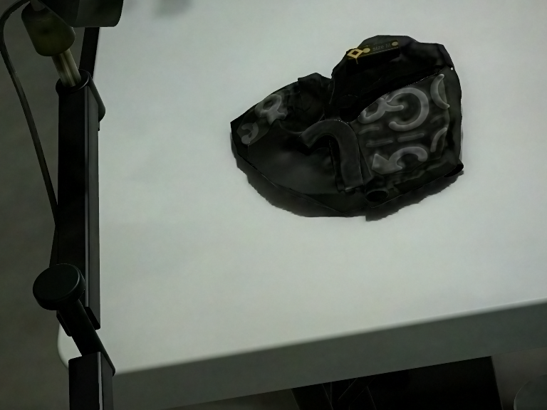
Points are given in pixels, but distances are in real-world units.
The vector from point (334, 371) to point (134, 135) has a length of 0.3 m.
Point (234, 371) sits 1.6 m from the camera.
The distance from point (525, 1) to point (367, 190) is 0.3 m.
